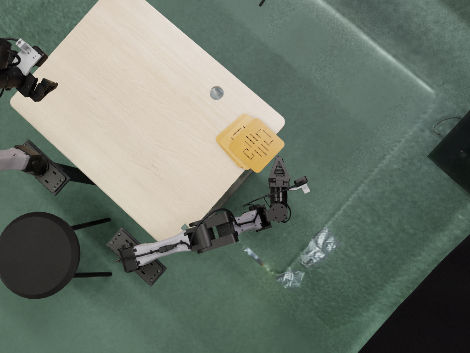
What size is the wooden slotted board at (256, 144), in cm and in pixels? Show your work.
True size ≈ 14.2 cm
Edge pixels: (242, 160), (271, 130)
Size in the image = √((271 - 242)² + (160 - 130)²) = 42 px
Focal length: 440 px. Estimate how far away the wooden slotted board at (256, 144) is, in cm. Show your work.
Distance = focal length · true size / size in the image = 440 · 14.2 / 42 = 148.8 cm
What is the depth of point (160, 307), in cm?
212.8
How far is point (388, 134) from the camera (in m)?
2.139
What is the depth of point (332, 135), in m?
2.157
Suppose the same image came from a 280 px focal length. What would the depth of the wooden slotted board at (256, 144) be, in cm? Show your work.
Distance = focal length · true size / size in the image = 280 · 14.2 / 42 = 94.7 cm
